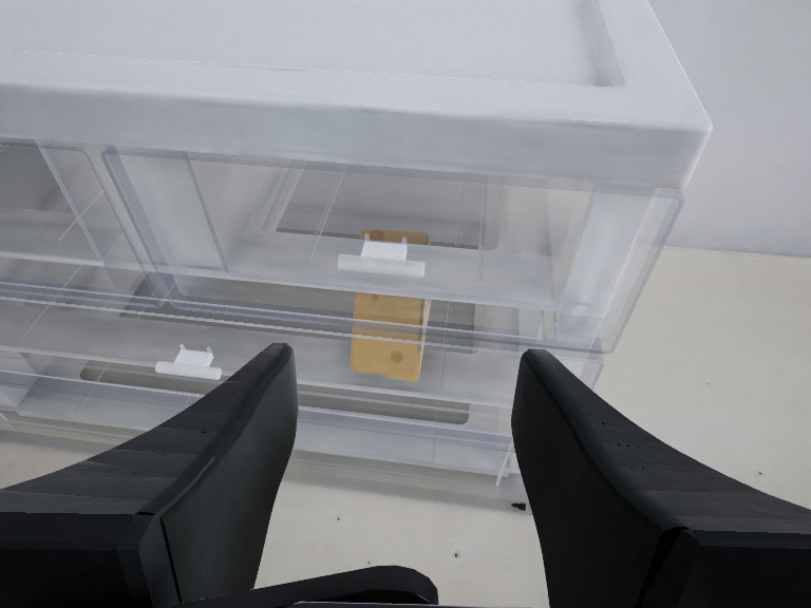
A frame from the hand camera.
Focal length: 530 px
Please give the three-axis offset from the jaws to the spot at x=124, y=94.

left 7.8 cm, up 5.9 cm, forward 4.9 cm

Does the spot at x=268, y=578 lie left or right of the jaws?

left

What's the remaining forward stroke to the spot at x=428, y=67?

roughly 7.1 cm

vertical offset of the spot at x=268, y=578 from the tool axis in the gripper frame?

down 18.0 cm

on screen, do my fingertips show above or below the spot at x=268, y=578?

above

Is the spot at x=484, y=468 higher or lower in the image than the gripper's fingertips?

lower

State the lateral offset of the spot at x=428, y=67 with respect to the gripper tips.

right 0.6 cm

